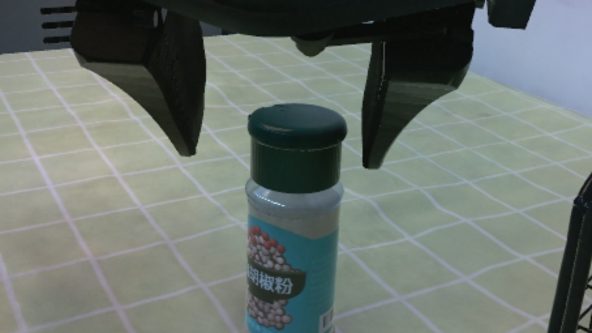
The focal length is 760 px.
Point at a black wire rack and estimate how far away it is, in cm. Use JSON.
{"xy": [588, 212], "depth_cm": 17.9}
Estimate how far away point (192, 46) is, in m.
0.248
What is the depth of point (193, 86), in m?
0.257
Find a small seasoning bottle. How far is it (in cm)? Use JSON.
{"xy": [295, 301], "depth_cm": 28.6}
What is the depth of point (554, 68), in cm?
64.6
